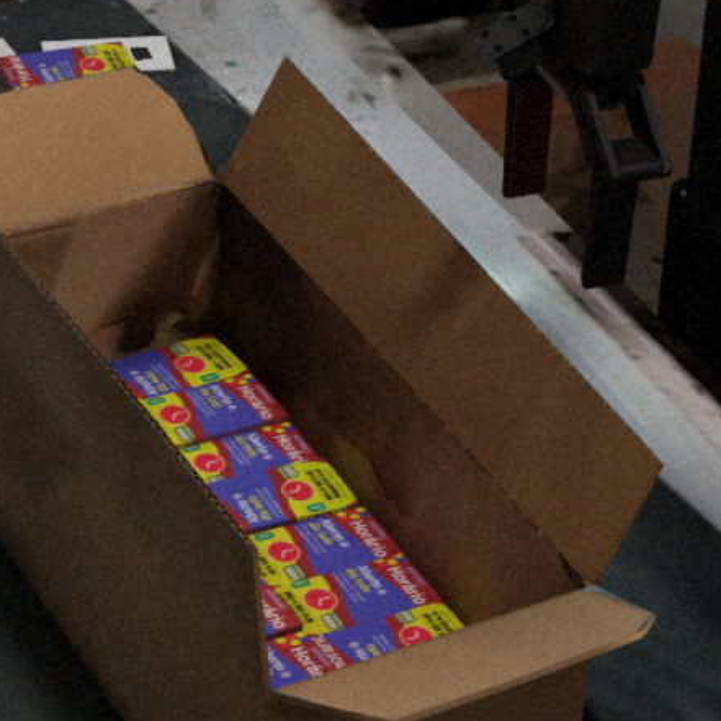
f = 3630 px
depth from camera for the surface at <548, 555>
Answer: 1.88 meters
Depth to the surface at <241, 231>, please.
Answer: 2.16 meters
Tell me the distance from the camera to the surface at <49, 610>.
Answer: 2.03 meters
